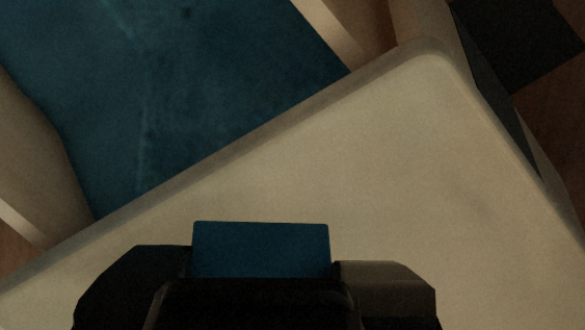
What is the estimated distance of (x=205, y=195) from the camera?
24.0 centimetres

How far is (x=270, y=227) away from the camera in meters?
0.20

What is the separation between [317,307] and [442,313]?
0.15 metres

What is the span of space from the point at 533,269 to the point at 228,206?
86mm

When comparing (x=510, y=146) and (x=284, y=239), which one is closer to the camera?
(x=284, y=239)

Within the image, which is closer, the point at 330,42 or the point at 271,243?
the point at 271,243

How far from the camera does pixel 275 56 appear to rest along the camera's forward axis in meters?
0.27

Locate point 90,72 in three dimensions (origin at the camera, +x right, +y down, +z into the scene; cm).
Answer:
(-6.3, -2.9, 28.8)

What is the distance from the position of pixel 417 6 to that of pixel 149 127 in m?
0.09

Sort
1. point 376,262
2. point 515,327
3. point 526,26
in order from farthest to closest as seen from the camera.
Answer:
point 526,26 → point 515,327 → point 376,262

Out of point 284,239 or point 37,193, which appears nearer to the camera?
point 284,239

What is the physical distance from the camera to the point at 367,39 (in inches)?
9.63

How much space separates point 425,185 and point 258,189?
0.04 meters

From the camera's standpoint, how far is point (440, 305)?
0.869ft

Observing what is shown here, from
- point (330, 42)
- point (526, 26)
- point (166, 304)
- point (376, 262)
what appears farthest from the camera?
point (526, 26)

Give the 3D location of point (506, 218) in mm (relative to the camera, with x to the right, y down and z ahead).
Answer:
(57, 14, 246)

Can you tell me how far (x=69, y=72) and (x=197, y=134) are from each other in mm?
49

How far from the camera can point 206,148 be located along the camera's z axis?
0.900ft

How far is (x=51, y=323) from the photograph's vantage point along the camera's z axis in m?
0.27

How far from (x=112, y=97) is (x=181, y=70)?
0.085 ft

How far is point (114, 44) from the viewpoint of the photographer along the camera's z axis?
0.28 m

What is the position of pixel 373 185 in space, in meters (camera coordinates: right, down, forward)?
(0.021, 0.005, 0.239)

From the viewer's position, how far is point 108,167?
290 mm
